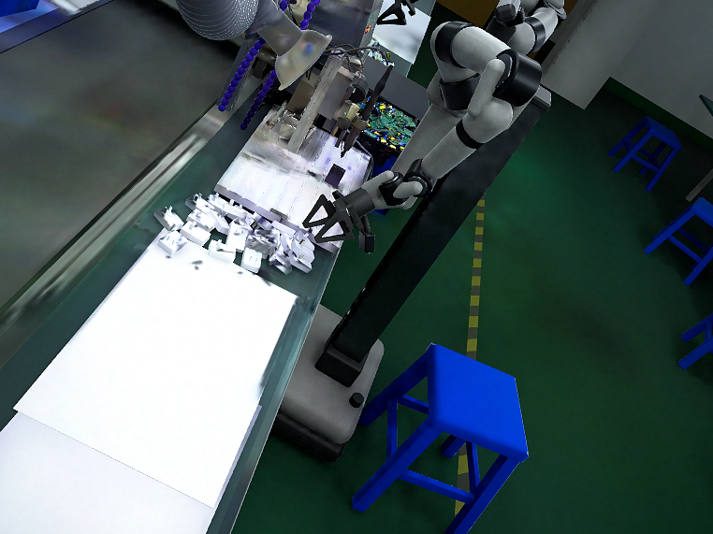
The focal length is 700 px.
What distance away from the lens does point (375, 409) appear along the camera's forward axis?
7.398ft

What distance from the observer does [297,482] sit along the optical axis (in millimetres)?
2032

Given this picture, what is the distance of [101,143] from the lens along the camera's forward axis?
4.994 ft

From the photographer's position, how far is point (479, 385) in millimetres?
2023

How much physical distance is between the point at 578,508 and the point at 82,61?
85.95 inches

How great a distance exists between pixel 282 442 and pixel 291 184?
0.846 meters

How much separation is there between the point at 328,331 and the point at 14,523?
4.781ft

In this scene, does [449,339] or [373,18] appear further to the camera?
[449,339]

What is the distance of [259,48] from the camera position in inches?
68.23

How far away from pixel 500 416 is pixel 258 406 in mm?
983

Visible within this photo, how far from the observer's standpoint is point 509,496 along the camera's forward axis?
240.3 cm

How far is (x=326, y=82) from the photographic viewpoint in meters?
1.706

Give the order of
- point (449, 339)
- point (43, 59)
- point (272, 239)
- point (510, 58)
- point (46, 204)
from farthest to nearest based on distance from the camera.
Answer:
point (449, 339), point (43, 59), point (272, 239), point (46, 204), point (510, 58)

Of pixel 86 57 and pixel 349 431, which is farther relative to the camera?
pixel 349 431

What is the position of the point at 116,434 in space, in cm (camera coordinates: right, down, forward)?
(-35.2, 24.6, 102.1)

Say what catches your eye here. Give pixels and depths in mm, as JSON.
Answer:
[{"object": "white sheet", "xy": [200, 323], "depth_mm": 1263}, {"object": "fume hood", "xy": [306, 46], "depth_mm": 1542}, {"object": "loose plug housing", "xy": [188, 233], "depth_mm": 1411}, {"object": "machine fixture", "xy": [335, 75], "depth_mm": 1688}, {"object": "blue stool", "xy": [491, 407], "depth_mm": 1977}]

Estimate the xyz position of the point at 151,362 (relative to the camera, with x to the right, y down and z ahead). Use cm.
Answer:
(-33.8, 15.7, 114.6)

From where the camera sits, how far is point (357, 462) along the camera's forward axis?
2.194 m
